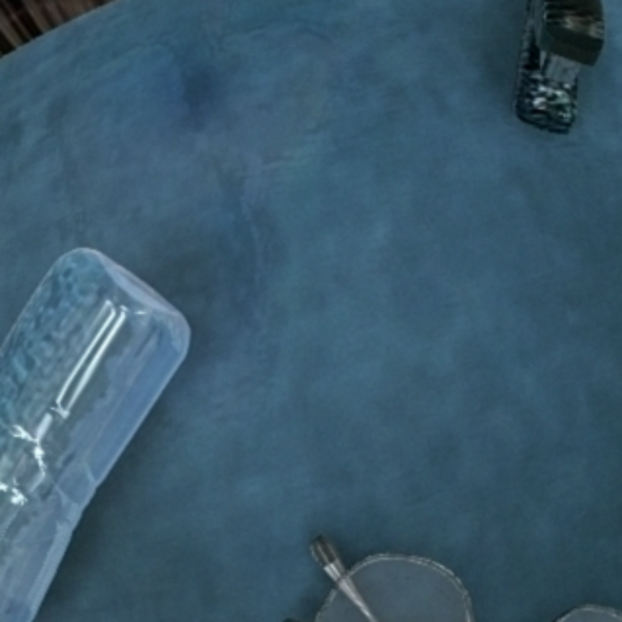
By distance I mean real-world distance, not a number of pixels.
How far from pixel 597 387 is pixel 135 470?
172 millimetres

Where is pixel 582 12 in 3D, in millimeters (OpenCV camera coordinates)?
(104, -131, 162)

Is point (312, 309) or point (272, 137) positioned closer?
point (312, 309)

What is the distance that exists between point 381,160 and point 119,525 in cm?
17.4

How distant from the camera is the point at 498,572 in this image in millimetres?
141

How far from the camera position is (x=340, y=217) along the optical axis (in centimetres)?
19.3

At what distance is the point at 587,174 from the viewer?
7.48 inches

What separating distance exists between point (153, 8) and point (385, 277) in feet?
0.764

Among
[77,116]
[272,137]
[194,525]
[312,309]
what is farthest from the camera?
[77,116]

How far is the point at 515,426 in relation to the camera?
0.517ft

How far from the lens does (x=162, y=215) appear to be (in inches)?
8.02

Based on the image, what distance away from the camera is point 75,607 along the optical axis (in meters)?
0.153

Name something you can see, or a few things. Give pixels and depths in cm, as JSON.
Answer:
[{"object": "black stapler", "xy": [552, 104], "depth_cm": 19.4}]

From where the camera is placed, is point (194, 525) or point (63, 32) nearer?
point (194, 525)

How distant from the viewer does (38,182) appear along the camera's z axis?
8.80 inches

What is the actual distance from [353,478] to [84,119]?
0.723 feet

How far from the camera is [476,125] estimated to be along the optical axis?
0.667 ft

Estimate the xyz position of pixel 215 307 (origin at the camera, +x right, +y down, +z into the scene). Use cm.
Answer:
(-3.6, -0.2, 18.6)
